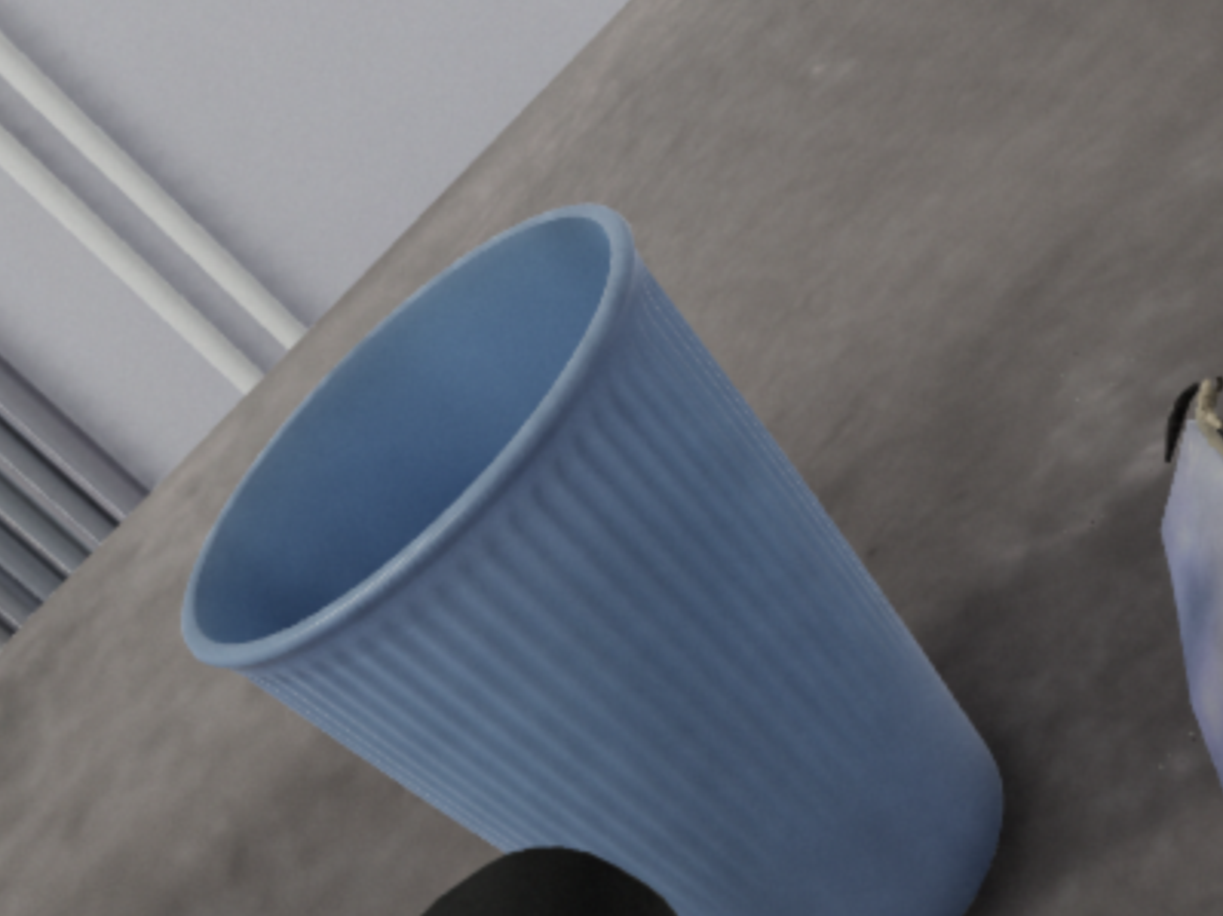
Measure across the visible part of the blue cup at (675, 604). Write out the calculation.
Actual span ~ 12.1 cm
Endpoints: (322, 381), (1002, 811)
Apparent span = sqrt((1002 - 322)**2 + (811 - 381)**2) = 805 px
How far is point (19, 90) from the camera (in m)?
1.325
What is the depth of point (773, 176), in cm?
52.2
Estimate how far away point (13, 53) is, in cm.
131.6
